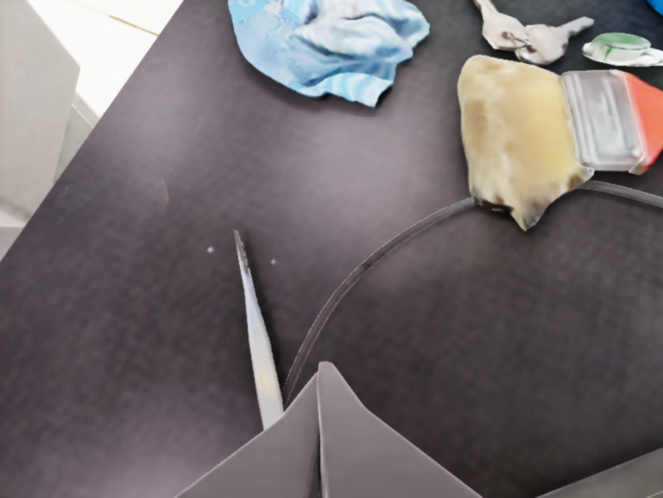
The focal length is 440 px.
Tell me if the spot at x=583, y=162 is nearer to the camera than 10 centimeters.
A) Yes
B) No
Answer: B
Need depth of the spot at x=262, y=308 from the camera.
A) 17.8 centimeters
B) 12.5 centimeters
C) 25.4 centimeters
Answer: A
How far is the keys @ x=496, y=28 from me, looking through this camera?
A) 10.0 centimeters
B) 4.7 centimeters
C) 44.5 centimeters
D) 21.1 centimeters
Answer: D
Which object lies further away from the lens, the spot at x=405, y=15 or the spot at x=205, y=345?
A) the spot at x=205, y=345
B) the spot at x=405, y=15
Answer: B
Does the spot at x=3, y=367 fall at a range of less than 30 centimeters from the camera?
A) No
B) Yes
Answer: B
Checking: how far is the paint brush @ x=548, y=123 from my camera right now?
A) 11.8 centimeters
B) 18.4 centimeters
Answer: B
